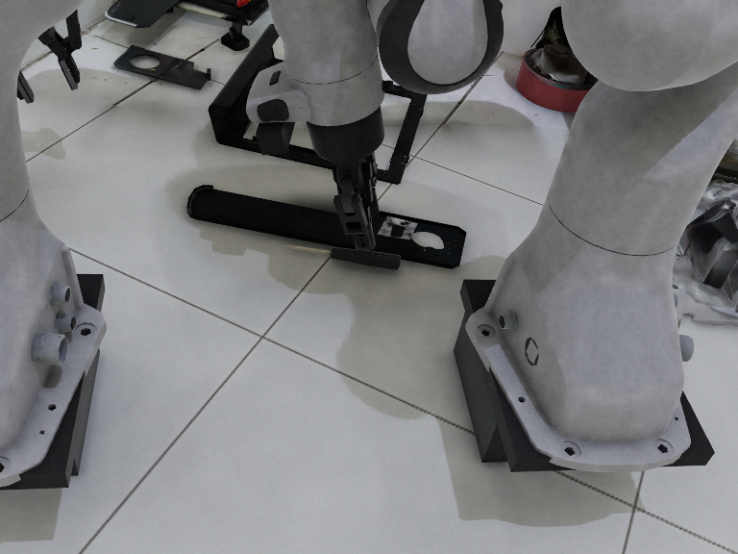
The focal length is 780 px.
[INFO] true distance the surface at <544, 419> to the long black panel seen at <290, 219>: 45.0cm
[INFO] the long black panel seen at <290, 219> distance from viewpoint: 96.2cm
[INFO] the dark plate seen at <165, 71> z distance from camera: 117.5cm
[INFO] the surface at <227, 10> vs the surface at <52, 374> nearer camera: the surface at <52, 374>
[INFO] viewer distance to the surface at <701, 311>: 92.7cm
